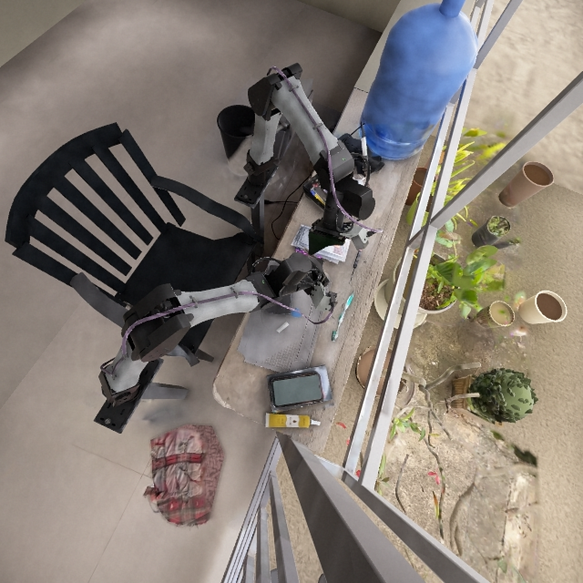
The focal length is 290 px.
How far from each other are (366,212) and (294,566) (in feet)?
2.35

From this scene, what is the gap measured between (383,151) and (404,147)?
0.08 m

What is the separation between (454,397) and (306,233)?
2.359ft

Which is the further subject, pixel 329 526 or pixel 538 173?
pixel 538 173

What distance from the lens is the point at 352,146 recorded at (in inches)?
44.45

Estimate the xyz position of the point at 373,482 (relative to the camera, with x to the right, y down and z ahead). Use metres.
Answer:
(0.159, 0.369, 0.562)

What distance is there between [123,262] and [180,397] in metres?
0.61

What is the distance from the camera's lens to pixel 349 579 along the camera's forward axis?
219mm

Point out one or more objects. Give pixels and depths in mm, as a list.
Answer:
- black phone [295,384]: 835 mm
- red plaid cloth [189,490]: 1206 mm
- flat grey panel [296,346]: 898 mm
- black open tool box [316,187]: 1104 mm
- blue plastic container [409,64]: 878 mm
- black chair [175,249]: 1184 mm

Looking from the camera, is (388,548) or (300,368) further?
(300,368)

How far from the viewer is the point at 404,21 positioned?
880 mm

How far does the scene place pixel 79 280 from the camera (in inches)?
33.85

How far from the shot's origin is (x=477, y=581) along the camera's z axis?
0.26 m

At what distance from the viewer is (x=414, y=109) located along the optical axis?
3.228 ft

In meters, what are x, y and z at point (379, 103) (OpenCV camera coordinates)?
(0.314, -0.672, 1.038)

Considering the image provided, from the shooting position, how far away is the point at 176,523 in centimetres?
117.1

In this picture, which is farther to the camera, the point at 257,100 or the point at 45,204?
the point at 45,204

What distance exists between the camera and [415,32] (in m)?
0.85
